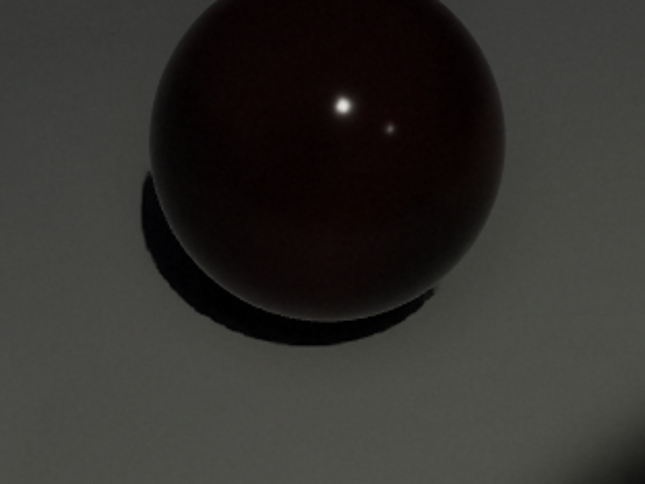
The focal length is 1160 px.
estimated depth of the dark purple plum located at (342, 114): 14.2 cm
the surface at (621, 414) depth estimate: 16.8 cm
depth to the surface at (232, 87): 14.6 cm
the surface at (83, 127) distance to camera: 20.5 cm
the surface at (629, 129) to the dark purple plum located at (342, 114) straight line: 8.3 cm
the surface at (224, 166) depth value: 14.6 cm
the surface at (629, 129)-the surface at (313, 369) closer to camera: the surface at (313, 369)
